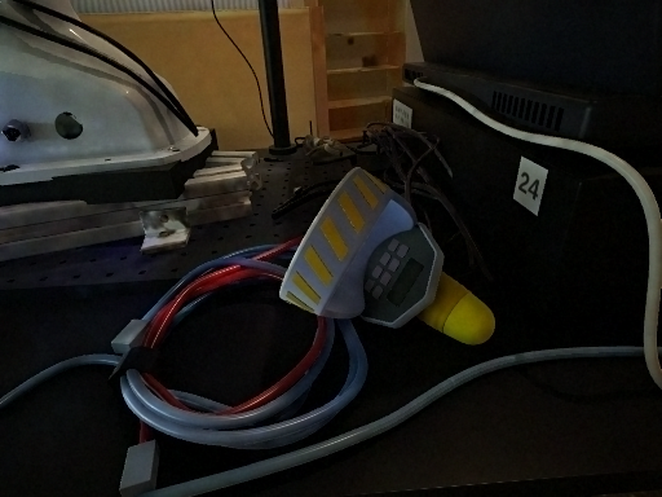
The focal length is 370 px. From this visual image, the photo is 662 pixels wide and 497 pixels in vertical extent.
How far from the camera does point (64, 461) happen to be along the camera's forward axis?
174 millimetres

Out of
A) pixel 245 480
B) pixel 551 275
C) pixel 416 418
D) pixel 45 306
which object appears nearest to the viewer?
pixel 245 480

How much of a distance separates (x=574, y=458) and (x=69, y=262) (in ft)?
1.210

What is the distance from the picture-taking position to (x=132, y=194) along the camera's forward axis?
319 mm

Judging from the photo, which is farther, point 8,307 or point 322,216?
point 8,307

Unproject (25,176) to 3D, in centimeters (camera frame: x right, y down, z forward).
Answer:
(-24.9, -5.8, 30.4)

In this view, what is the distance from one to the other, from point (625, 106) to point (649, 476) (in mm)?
170

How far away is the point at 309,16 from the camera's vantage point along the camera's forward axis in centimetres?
133.0

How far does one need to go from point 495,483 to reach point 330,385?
0.288 feet

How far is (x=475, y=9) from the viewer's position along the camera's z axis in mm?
327

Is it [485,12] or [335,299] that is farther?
[485,12]

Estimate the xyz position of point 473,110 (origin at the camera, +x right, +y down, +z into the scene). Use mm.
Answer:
(105, -101, 275)

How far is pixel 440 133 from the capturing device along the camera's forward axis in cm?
37.6

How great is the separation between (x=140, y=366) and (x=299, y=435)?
92 millimetres

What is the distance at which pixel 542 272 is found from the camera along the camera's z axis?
222 millimetres

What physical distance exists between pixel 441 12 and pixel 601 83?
0.249 m

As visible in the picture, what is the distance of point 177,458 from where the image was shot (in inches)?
6.78

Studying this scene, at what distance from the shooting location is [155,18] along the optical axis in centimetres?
120.4

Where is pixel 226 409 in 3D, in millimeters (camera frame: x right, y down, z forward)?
(-49, 76, 177)

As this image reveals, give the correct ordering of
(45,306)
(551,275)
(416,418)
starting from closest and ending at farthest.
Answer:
(416,418), (551,275), (45,306)

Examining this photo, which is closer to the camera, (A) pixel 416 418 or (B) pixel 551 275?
(A) pixel 416 418

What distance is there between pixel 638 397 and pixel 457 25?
354 mm

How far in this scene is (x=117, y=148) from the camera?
1.085 feet
